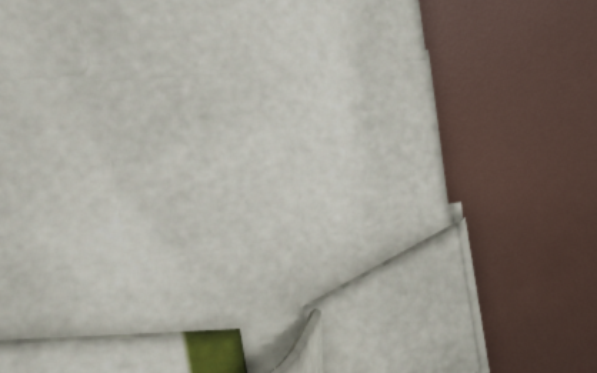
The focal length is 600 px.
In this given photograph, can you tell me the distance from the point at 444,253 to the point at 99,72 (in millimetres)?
162

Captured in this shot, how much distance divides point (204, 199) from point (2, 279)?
0.259 ft

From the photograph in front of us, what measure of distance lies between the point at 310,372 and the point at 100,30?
149mm

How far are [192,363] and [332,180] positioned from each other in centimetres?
9.4

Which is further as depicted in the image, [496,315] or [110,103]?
[496,315]

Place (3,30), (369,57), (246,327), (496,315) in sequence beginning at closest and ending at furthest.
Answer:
(3,30) < (246,327) < (369,57) < (496,315)

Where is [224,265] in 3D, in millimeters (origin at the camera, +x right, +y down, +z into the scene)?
(-30, 32, 240)

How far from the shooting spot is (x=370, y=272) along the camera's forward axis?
0.841 feet

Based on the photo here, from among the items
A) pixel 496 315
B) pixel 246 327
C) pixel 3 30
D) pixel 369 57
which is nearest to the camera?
pixel 3 30

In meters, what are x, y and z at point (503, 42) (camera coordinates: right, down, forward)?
(0.097, -0.068, 0.293)

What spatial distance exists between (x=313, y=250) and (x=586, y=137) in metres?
0.157

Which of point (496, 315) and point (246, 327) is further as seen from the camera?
point (496, 315)

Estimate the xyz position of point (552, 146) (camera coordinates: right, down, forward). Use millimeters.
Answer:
(125, -19, 301)

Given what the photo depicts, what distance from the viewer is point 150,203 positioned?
0.231 m

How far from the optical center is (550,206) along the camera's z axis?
30.0cm

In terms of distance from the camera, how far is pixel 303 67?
0.254m

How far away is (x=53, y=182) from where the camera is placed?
0.722 ft

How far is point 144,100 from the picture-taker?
23.2 centimetres

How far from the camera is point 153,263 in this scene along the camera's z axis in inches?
9.08

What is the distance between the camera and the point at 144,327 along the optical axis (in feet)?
0.750

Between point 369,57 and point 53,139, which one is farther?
point 369,57

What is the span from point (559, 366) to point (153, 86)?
23.6 cm

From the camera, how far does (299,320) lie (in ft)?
0.818
